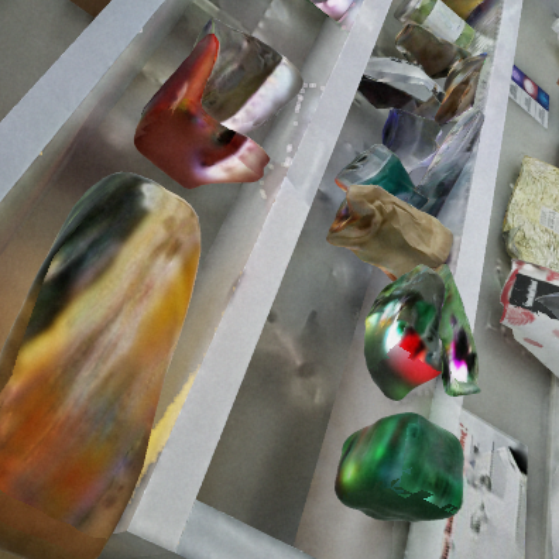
Input: I'm checking: the green pouch at (414, 475) further than 0.3 metres from the camera? (yes/no)
Output: yes
Input: From the point at (534, 395), how far is the green pouch at (414, 475)? (in meters) Leave out the unit.
Output: 0.614
Input: depth from camera for the point at (387, 441)
(in meters) Leave out the unit.
Output: 0.531
Input: From the camera, how far is the point at (321, 425)? (in meters) Leave out the unit.
Output: 0.798
